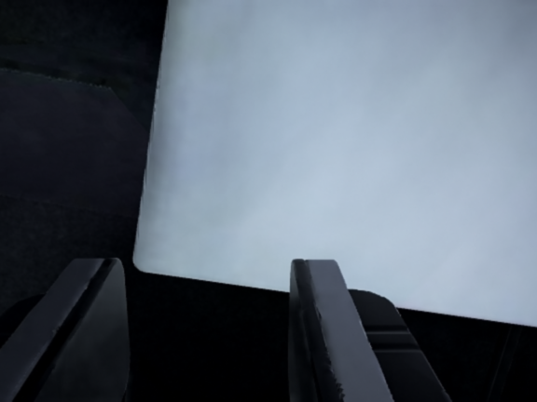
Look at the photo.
<question>If we only count the gripper's forward direction, how far is the surface at x=218, y=20 from the fingertips? Answer in a sentence.</question>
<answer>The gripper's remaining advance to be level with the surface at x=218, y=20 is 0.065 meters.</answer>
<question>The surface at x=297, y=149: how do the jaws need to move on all three axes to get there? Answer in a sentence.</question>
<answer>In the end effector's own frame, reaching the surface at x=297, y=149 takes a move of 0.021 meters right, 0.015 meters up and 0.067 meters forward.</answer>
<question>Teleop check — nudging the hand 0.04 meters forward, would it still be short of the surface at x=351, y=237?</question>
<answer>yes</answer>
